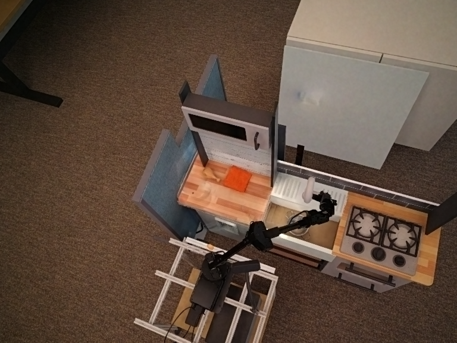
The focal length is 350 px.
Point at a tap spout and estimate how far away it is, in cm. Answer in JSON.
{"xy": [309, 190], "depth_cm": 131.4}
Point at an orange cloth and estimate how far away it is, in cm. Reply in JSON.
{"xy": [241, 183], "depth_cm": 158.9}
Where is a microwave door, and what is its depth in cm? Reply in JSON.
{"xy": [194, 122], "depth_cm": 128.4}
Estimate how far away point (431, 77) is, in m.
1.573
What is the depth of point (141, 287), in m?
1.983
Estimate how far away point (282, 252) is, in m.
1.865
